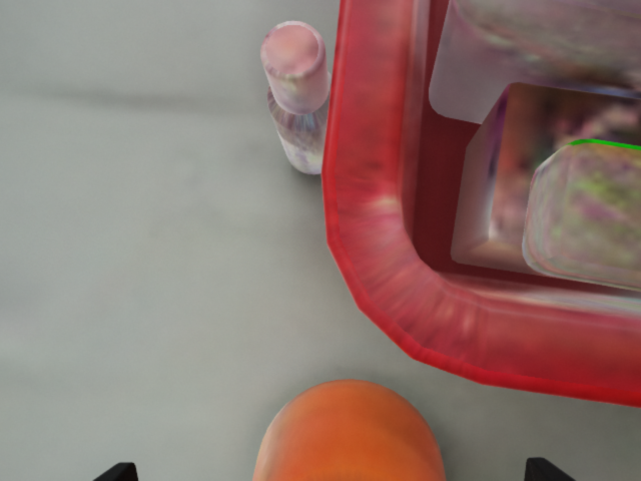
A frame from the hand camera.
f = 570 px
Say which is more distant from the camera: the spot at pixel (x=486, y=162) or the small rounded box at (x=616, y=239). Between the spot at pixel (x=486, y=162) and the small rounded box at (x=616, y=239), the one lying at greater depth is the spot at pixel (x=486, y=162).
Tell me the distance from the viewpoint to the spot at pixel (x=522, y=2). The spot at pixel (x=522, y=2) sits 5 inches from the camera.
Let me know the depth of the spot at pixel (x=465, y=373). Relative to the camera, the spot at pixel (x=465, y=373) sits at a depth of 4 inches.
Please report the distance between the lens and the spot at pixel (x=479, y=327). The depth of the spot at pixel (x=479, y=327) is 4 inches.
